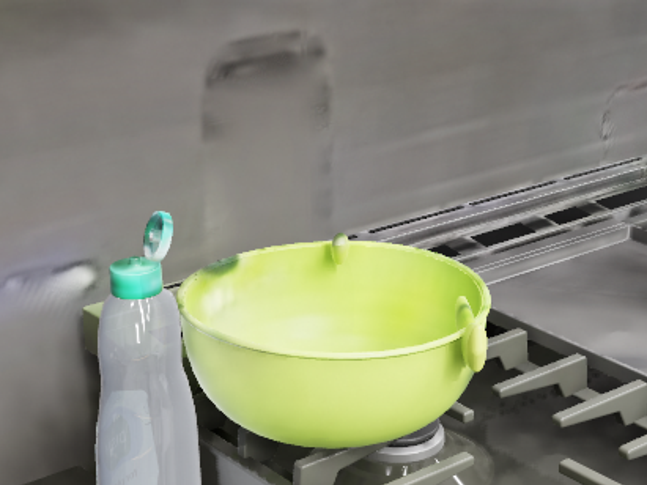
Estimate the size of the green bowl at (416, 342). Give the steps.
True span: about 18.2 cm
Edge pixels: (193, 370), (487, 313)
Apparent span = sqrt((487 - 193)^2 + (370 - 313)^2) = 299 px
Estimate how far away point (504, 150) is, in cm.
129.0
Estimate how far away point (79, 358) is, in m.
1.058
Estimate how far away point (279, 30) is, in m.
1.094
